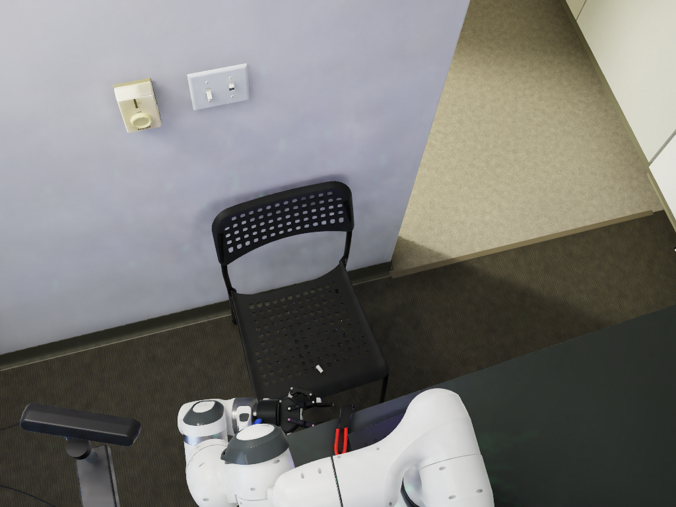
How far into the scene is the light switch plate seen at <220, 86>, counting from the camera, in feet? 5.0 ft
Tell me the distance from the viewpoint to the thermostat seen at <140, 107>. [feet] 4.8 ft
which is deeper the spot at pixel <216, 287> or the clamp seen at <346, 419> The spot at pixel <216, 287>
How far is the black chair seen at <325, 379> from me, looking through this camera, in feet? 6.8 ft
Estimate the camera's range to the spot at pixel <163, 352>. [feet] 8.3 ft
